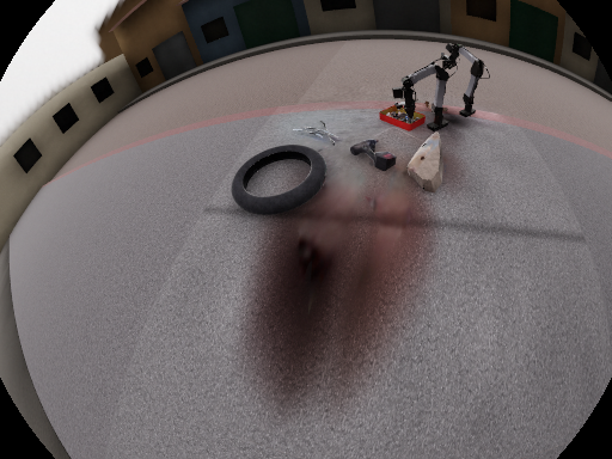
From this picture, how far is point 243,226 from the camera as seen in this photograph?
1114 millimetres

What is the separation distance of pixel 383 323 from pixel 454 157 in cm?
104.9

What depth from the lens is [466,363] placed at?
1.783 ft

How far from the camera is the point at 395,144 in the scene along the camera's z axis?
4.258 feet

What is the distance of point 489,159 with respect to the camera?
42.22 inches

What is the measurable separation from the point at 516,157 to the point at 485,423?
150.8 centimetres

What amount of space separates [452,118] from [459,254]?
4.052ft

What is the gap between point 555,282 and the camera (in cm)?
56.9

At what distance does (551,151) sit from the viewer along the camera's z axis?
1.013 metres

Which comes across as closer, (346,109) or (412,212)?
(412,212)

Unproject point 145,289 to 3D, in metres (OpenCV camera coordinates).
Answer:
(-0.836, 0.314, 0.991)

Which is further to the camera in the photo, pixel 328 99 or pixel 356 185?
pixel 328 99

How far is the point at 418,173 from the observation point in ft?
3.301

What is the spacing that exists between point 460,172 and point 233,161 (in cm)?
143.0

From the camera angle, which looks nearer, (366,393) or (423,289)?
(366,393)

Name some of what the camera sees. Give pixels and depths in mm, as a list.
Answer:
- black tyre (317, 175): 1104 mm
- red tray (396, 123): 1406 mm
- black cordless impact wrench (380, 159): 1126 mm
- long curved beige panel (418, 166): 1037 mm

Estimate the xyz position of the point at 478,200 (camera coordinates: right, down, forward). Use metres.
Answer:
(0.841, -0.143, 0.919)

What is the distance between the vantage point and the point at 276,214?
1117 mm
